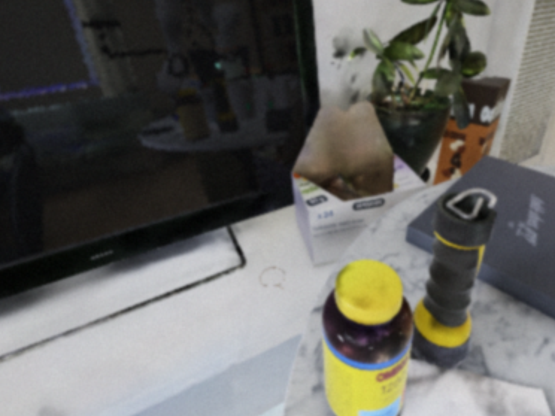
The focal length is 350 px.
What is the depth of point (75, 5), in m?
0.53
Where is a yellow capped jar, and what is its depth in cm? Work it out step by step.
Location: (376, 388)
Edge pixels: (323, 357), (408, 366)
Span in pixels = sqrt((408 - 323)^2 + (366 - 357)^2) = 85 px
Real span ≈ 7.4 cm
Distance from the camera = focal length * real span / span in pixels = 350 * 7.4 / 85 = 30.5 cm
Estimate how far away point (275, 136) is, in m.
0.75
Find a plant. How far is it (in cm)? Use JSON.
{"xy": [424, 125], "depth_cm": 78.1}
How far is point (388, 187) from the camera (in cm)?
86.3
